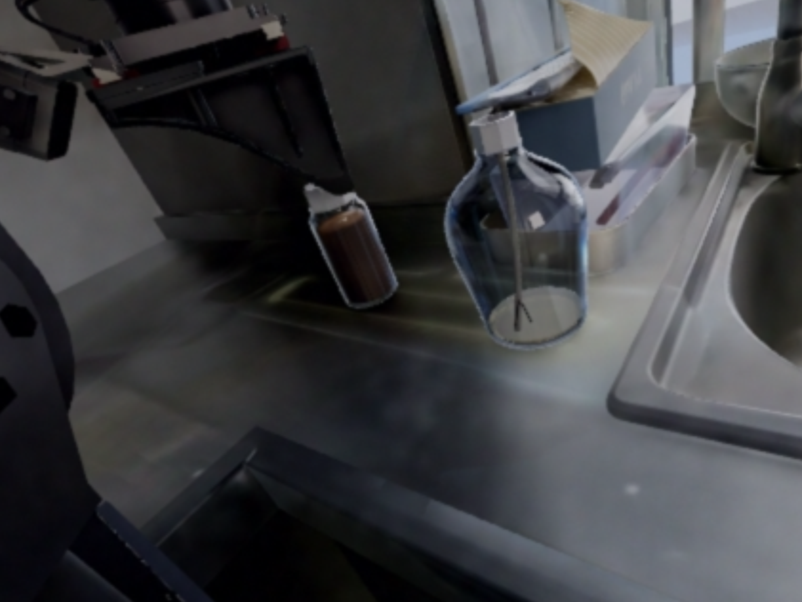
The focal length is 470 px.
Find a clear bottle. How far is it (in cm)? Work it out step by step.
Position in the image: (496, 208)
Edge pixels: (500, 112), (534, 348)
Size in pixels = √((534 - 500)² + (348 - 112)²) = 238 px
Real size ≈ 11.2 cm
Distance from the camera = focal length · real size / size in pixels = 470 · 11.2 / 238 = 22.1 cm
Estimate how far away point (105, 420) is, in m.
0.305
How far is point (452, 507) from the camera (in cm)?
17.9
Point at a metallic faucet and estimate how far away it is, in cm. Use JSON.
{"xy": [789, 119], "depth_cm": 33.5}
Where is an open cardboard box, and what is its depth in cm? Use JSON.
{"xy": [576, 128], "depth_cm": 25.2}
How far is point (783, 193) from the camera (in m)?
0.360
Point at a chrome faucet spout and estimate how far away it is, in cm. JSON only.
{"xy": [797, 4], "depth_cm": 30.6}
